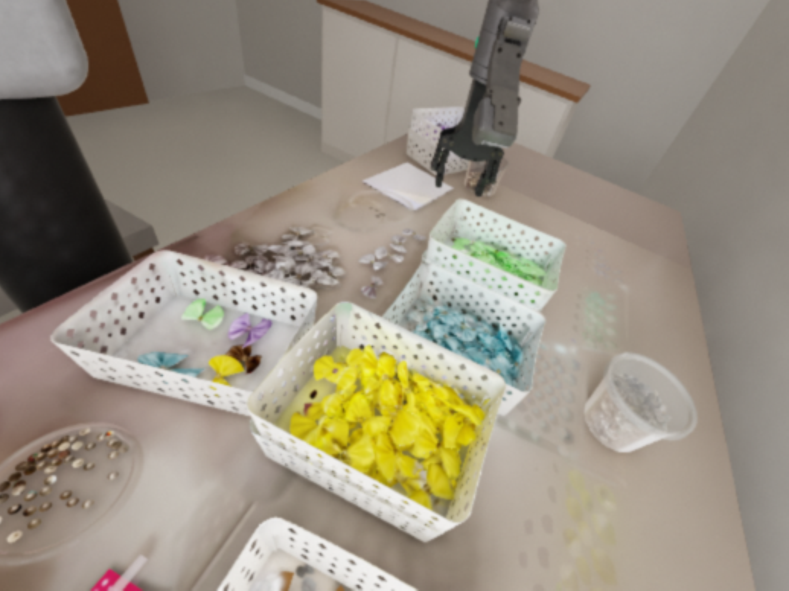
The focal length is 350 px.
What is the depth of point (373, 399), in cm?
34.6
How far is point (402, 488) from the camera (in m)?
0.299
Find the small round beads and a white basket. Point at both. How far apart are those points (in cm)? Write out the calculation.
Small round beads: pixel (28, 469), depth ~ 27.3 cm
White basket: pixel (169, 334), depth ~ 38.4 cm
Offset in the image plane ~ 9.3 cm
Depth offset = 38.4 - 27.3 = 11.1 cm
Distance = sqrt(offset in the image plane**2 + depth offset**2) = sqrt(9.3**2 + 11.1**2) = 14.5 cm
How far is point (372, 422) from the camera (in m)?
0.316
